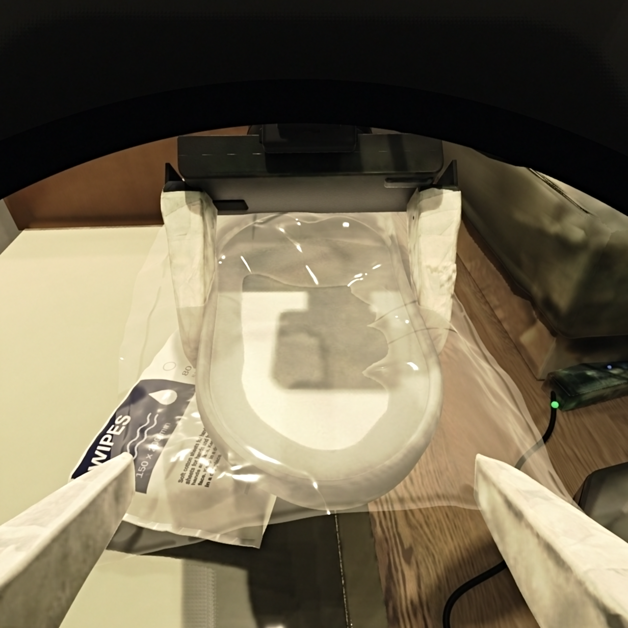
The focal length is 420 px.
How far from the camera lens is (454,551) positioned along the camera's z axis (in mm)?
747

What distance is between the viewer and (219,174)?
0.17m

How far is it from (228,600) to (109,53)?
0.24 meters

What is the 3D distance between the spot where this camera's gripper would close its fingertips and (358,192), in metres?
0.12

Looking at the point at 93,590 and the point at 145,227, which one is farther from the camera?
the point at 145,227

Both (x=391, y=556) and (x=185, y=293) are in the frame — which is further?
(x=391, y=556)

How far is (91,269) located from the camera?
1.395 ft

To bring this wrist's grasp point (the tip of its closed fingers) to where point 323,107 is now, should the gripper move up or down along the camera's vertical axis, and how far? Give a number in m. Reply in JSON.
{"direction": "up", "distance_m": 0.056}

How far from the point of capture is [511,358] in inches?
43.70

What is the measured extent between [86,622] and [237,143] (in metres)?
0.23

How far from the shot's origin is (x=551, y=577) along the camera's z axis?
3.25 inches

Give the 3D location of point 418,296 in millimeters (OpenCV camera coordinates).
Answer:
(44, -7, 179)

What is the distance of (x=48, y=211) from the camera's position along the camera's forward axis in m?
0.48

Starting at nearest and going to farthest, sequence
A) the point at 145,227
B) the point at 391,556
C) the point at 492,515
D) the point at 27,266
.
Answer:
the point at 492,515 → the point at 27,266 → the point at 145,227 → the point at 391,556

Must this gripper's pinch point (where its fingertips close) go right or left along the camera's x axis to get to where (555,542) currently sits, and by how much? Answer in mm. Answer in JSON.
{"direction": "right", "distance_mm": 50}

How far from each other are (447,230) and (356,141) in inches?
2.07

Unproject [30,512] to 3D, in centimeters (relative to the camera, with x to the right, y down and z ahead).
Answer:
(-6.1, 4.3, 9.2)

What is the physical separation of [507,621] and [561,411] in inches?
19.10

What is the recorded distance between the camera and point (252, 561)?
0.22 metres

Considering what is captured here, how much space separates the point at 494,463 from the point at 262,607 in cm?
14.8

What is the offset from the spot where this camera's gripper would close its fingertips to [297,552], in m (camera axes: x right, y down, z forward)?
(-0.006, 0.076, 0.095)

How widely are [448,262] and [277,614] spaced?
0.589ft

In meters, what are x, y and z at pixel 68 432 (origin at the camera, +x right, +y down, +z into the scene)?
(-0.160, 0.078, 0.276)

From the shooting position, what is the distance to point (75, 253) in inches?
17.66

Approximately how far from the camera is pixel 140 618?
7.78 inches

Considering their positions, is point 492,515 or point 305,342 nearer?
point 492,515

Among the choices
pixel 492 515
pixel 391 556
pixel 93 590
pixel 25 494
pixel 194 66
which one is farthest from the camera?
pixel 391 556
